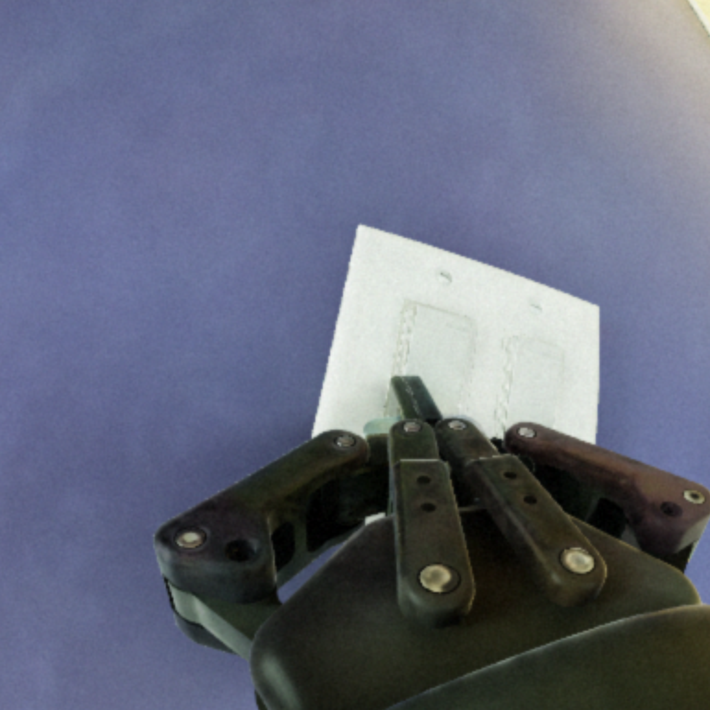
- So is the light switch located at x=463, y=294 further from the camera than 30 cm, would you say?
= No
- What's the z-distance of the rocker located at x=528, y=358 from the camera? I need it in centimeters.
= 19.3
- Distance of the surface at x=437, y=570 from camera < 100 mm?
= Yes
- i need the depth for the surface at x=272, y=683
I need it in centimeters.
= 5.6
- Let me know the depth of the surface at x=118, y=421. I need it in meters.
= 0.154
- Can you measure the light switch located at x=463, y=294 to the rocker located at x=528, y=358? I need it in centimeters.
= 3.9
